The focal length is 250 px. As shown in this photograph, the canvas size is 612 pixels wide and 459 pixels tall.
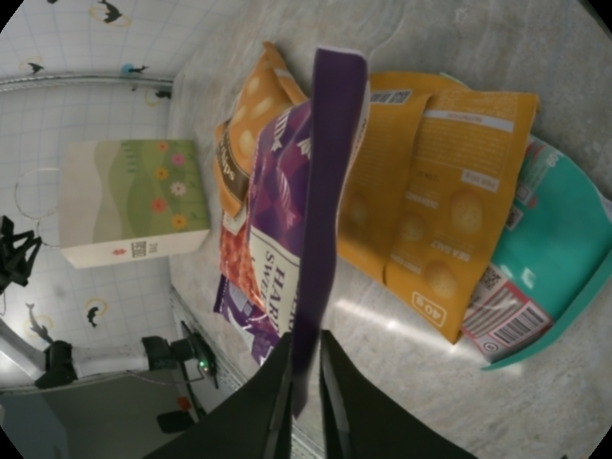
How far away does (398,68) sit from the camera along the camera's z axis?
153mm

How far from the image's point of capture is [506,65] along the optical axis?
97 millimetres

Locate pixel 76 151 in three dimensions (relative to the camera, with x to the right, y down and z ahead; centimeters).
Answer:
(-41.3, -14.1, 29.9)

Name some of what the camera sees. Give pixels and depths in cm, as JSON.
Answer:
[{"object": "paper bag", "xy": [140, 221], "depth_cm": 34.4}]

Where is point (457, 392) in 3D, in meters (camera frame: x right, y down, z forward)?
(0.117, 0.126, 0.140)

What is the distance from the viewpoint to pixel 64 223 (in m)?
0.26

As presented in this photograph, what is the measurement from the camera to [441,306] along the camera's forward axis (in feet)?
0.36

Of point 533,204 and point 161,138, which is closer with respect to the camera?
point 533,204

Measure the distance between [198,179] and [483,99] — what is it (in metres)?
0.46

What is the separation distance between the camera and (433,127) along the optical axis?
0.347 feet

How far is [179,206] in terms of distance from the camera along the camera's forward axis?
397 millimetres

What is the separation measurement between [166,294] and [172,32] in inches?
33.07

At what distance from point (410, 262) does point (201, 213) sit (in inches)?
15.09

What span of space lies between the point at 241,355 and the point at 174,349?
26.3 centimetres

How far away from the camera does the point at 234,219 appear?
0.985 feet

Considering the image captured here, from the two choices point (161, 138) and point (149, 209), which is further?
point (161, 138)

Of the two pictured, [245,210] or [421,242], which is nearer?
[421,242]

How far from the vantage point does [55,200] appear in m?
0.49
